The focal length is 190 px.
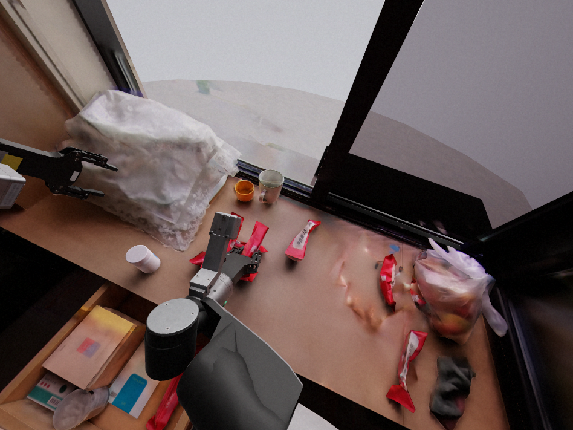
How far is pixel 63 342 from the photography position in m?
0.444

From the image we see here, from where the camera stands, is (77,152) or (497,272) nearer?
(77,152)

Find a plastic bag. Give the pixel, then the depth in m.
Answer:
(437, 283), 0.506 m

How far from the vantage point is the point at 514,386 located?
44.2 cm

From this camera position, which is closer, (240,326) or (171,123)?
(240,326)

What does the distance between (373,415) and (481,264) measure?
3.686 feet

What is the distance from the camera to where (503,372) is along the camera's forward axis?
486 mm

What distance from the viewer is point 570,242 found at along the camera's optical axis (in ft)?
1.450

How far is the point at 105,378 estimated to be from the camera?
448 millimetres

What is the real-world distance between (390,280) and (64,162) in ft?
2.615

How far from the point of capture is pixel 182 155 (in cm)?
53.8

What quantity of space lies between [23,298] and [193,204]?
1578 millimetres

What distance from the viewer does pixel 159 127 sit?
1.697ft

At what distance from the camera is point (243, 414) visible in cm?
18.0

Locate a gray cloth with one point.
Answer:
[449,401]

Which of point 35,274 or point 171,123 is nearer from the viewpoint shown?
point 171,123

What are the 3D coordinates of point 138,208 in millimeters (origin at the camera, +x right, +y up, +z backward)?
(-441, 21, -552)

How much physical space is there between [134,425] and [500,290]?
3.332 ft

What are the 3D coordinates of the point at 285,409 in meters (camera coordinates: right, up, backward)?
(-0.002, -0.191, -0.192)

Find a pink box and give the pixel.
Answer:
(100, 337)
